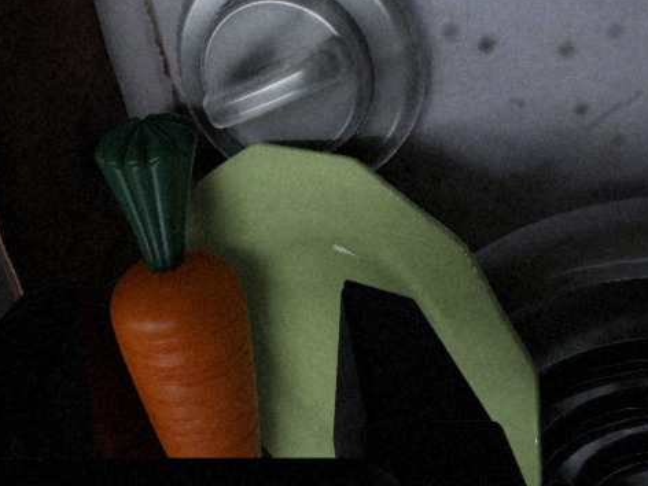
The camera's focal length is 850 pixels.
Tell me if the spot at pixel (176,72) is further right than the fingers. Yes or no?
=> No
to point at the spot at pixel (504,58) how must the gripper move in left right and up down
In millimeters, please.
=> right 51, up 36
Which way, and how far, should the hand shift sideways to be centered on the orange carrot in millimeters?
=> left 9
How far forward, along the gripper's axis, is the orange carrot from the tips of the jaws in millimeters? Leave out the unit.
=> 43
